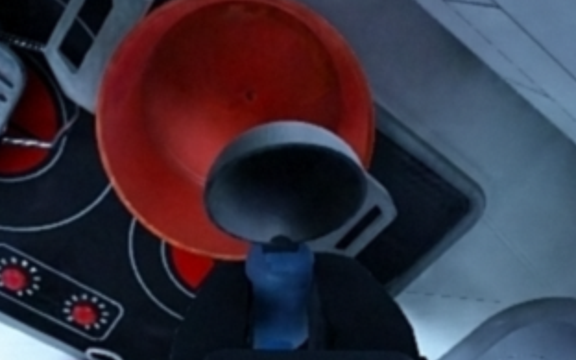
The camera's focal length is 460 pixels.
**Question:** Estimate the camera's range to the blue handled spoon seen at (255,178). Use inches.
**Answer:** 4.5 inches.

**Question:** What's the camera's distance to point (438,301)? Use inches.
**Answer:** 9.0 inches.

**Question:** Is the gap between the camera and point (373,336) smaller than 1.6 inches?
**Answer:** No.

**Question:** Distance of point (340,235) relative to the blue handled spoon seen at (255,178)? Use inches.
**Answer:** 2.2 inches.

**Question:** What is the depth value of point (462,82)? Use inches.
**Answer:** 7.4 inches.

